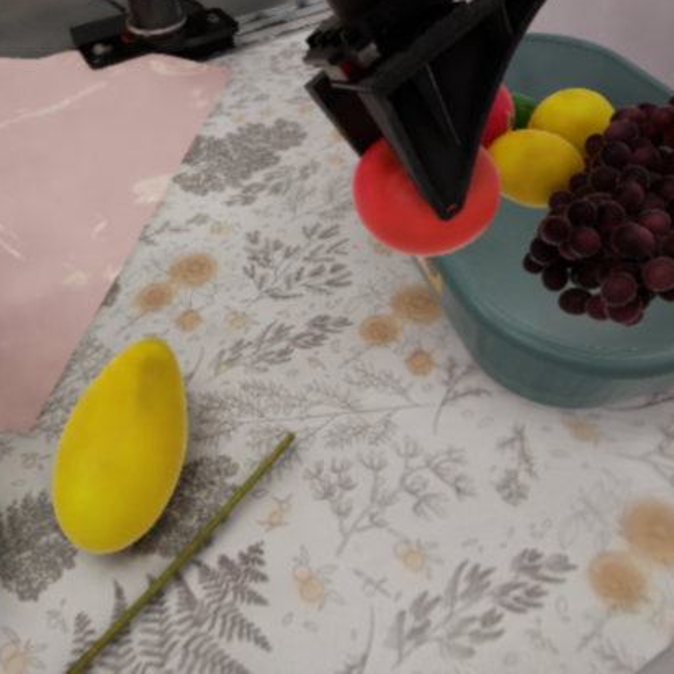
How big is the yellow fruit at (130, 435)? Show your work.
Actual size ≈ 11.6 cm
Opposite edges: (75, 546), (172, 351)
Size in pixels = √((172 - 75)² + (546 - 351)²) = 218 px
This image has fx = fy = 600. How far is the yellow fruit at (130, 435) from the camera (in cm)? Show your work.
Depth = focal length × actual size / size in pixels = 600 × 11.6 / 218 = 31.9 cm
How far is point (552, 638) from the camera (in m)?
0.301
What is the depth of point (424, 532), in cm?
34.1
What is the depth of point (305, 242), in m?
0.514
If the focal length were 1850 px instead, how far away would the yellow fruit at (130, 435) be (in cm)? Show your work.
Depth = focal length × actual size / size in pixels = 1850 × 11.6 / 218 = 98.4 cm
